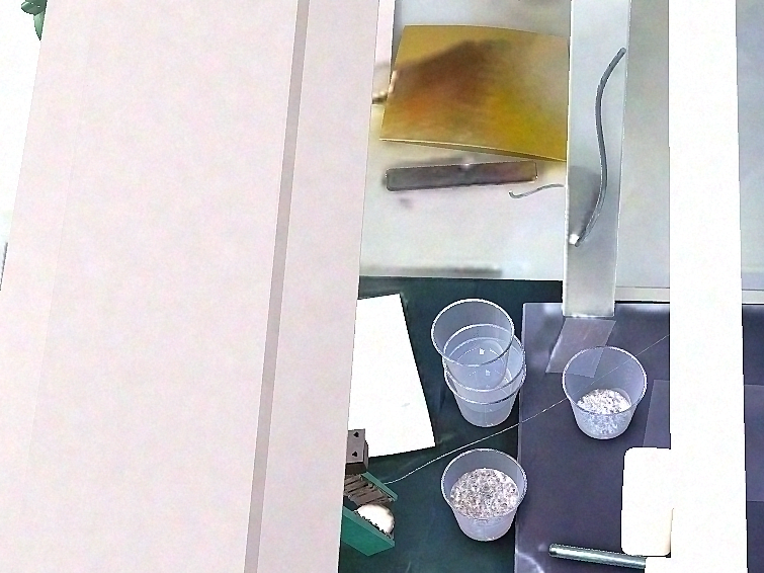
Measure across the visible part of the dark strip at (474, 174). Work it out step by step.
Real size ≈ 12.6 cm
Endpoints: (386, 180), (537, 171)
Size in the image = √((537 − 386)² + (180 − 171)²) = 151 px
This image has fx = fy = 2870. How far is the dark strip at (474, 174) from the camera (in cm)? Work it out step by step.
Depth = focal length × real size ÷ size in the image = 2870 × 12.6 ÷ 151 = 239.5 cm
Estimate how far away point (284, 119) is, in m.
0.967
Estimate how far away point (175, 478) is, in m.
0.885
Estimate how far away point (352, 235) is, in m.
0.982
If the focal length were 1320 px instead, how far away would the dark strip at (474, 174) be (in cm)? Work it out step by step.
Depth = focal length × real size ÷ size in the image = 1320 × 12.6 ÷ 151 = 110.1 cm
